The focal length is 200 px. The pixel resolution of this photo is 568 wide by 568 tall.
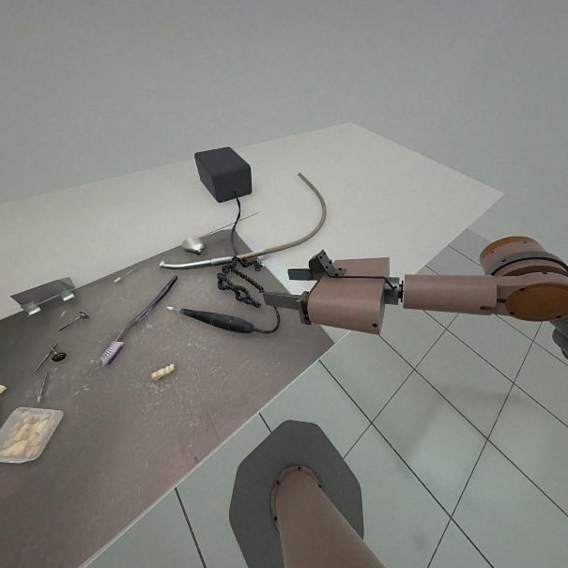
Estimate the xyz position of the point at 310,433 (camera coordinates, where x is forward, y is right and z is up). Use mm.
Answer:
(911, 118, -688)

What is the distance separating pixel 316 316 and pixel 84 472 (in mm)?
365

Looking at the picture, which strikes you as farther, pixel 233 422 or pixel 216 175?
pixel 216 175

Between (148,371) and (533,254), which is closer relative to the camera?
(533,254)

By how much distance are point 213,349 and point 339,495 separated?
935 mm

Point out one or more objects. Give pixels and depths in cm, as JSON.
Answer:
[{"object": "purple toothbrush", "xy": [110, 360], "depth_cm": 32.8}, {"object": "metal clip holder", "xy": [35, 293], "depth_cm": 34.4}, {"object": "black rotary handpiece", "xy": [204, 316], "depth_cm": 36.6}]

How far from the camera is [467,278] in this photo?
0.698 ft

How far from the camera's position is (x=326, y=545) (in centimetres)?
34.7

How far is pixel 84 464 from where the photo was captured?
25.9 cm

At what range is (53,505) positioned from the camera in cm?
23.7

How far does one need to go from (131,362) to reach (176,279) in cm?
17.4

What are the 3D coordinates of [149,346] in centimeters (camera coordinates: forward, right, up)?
(34.9, -24.0, -11.1)

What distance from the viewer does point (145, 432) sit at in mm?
283

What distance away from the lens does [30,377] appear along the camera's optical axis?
30.8 cm

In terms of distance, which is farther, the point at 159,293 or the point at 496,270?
the point at 159,293

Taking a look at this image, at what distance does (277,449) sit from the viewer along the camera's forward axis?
86.8cm

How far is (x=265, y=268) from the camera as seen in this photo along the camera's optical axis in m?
0.472

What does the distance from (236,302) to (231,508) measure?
898 mm
